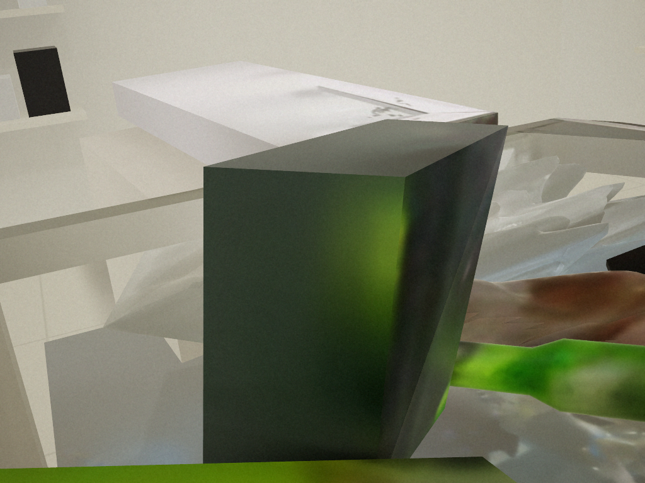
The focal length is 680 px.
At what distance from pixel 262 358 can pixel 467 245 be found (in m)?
0.064

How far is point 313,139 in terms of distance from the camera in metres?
0.185

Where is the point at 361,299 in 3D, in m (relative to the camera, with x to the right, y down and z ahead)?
(0.009, 0.014, 0.163)

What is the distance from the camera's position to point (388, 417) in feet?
0.589

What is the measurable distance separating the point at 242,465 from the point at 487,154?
0.105m

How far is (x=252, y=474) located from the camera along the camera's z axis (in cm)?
18.1

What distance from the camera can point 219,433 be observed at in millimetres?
206

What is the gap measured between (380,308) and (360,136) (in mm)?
50

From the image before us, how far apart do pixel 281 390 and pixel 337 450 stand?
0.023m

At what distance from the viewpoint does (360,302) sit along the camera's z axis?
0.164 m

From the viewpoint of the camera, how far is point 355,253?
0.159m

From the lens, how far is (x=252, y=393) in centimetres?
19.2

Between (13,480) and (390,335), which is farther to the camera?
(13,480)

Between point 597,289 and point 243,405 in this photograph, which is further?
point 597,289

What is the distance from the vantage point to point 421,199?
155 millimetres

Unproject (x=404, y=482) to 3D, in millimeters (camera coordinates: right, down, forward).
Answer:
(21, 61, 173)
